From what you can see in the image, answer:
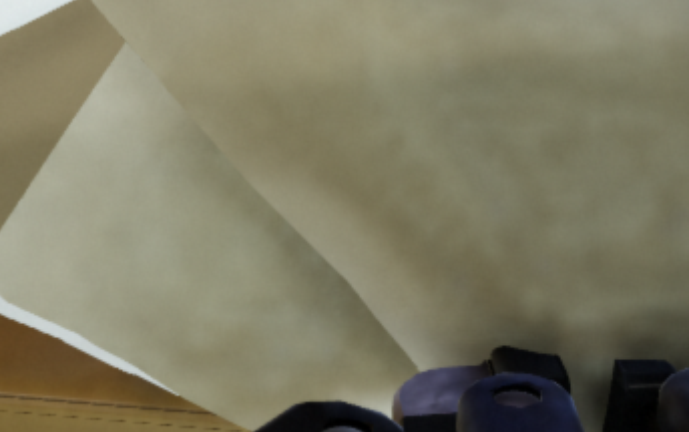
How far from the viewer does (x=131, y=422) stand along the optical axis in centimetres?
64.5

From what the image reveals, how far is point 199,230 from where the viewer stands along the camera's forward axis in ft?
0.621

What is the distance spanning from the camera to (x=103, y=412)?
0.645 m

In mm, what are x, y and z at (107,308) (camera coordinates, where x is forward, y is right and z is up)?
(182, -34, -13)

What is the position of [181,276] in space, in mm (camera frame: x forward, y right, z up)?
(187, -24, -9)

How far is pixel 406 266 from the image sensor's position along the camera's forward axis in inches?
5.75

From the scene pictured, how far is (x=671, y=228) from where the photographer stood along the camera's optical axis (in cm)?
13.4

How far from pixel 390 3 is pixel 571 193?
2.8cm

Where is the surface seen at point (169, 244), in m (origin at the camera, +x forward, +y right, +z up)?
(0.187, -0.026, -0.004)

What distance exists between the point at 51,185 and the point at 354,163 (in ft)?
0.182

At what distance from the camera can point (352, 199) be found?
14.6 centimetres

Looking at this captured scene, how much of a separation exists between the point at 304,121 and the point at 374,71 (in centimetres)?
1.2

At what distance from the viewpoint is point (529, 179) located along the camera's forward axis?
136mm

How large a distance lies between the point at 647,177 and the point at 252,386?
7.8 centimetres

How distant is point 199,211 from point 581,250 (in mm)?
72

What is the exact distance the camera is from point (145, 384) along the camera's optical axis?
65.0 cm

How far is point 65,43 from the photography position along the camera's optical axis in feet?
0.664

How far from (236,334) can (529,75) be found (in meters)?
0.074
